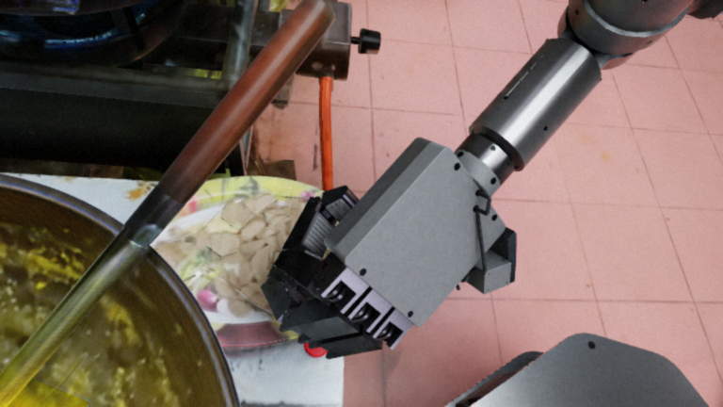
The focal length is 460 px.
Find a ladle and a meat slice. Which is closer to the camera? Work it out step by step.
Ladle: at (205, 146), depth ≈ 30.6 cm
Meat slice: at (230, 214), depth ≈ 58.0 cm
Depths: 30.6 < 58.0
Closer: ladle
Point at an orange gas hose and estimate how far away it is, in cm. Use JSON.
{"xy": [323, 96], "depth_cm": 65.8}
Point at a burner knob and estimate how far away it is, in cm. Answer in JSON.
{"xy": [373, 40], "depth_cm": 68.2}
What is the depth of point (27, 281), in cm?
37.8
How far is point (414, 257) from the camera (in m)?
0.316
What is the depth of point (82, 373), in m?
0.380
